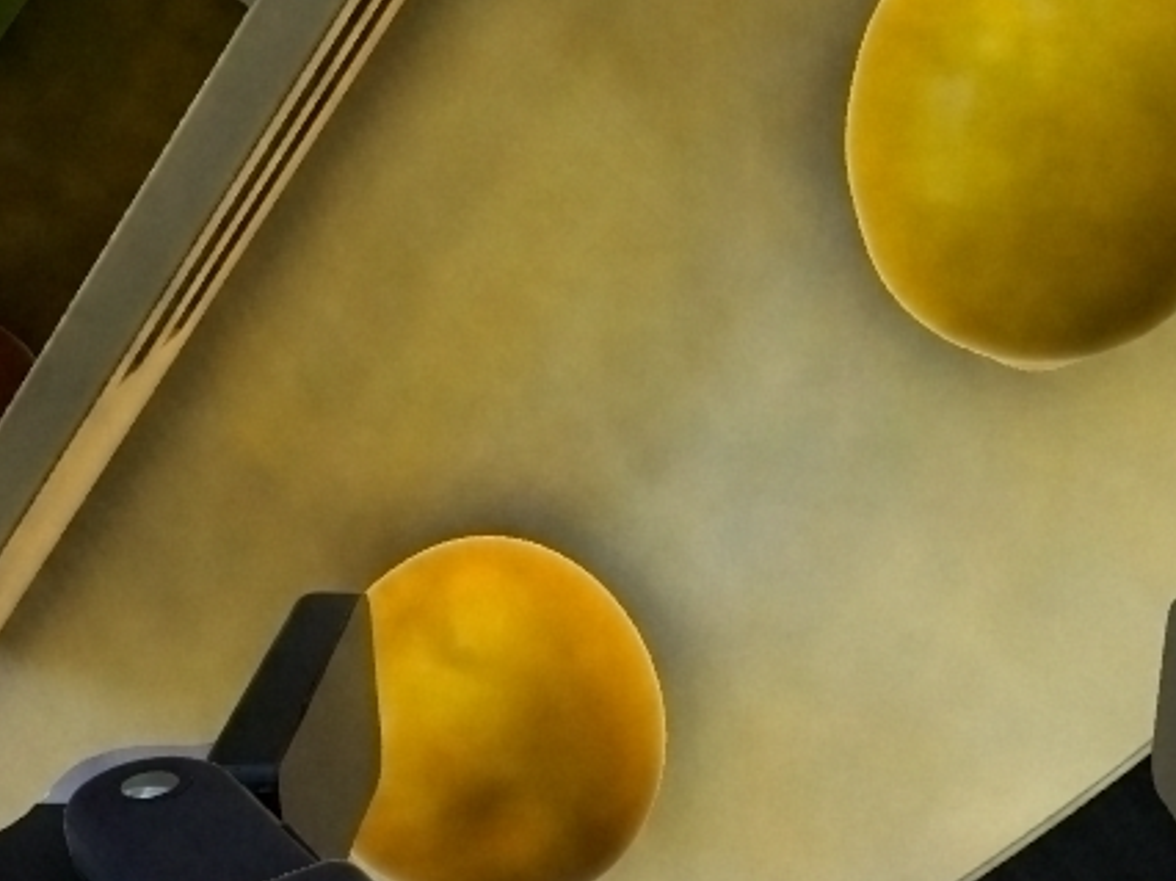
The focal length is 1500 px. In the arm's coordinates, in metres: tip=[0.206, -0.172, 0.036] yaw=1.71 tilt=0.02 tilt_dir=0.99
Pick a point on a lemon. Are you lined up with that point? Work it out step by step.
Lemon: at (1017, 233)
Spot straight below the gripper: (712, 393)
Gap right in the picture: about 0.035 m
Gap up in the picture: about 0.036 m
Picture right, in the arm's axes = (cos(yaw), sin(yaw)) = (cos(1.71), sin(1.71)) = (-0.139, 0.990)
Picture up, in the arm's axes = (-sin(yaw), cos(yaw)) = (-0.990, -0.139)
Move = gap right * picture right + gap up * picture up = 0.035 * (-0.139, 0.990) + 0.036 * (-0.990, -0.139) = (-0.041, 0.030) m
Goal = tip + move = (0.206, -0.172) + (-0.041, 0.030) = (0.165, -0.142) m
Length of the move = sqrt((-0.041)^2 + 0.030^2) = 0.051 m
Lined up (within 0.02 m)? 0.051 >= 0.02, so no
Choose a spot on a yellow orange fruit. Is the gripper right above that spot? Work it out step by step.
Yellow orange fruit: at (467, 755)
Spot straight below the gripper: (712, 393)
Gap right in the picture: about -0.035 m
Gap up in the picture: about -0.036 m
Picture right, in the arm's axes = (cos(yaw), sin(yaw)) = (cos(1.71), sin(1.71)) = (-0.139, 0.990)
Picture up, in the arm's axes = (-sin(yaw), cos(yaw)) = (-0.990, -0.139)
Move = gap right * picture right + gap up * picture up = -0.035 * (-0.139, 0.990) + (-0.036) * (-0.990, -0.139) = (0.041, -0.030) m
Goal = tip + move = (0.206, -0.172) + (0.041, -0.030) = (0.247, -0.202) m
Length of the move = sqrt(0.041^2 + (-0.030)^2) = 0.051 m
Lined up (within 0.02 m)? 0.051 >= 0.02, so no
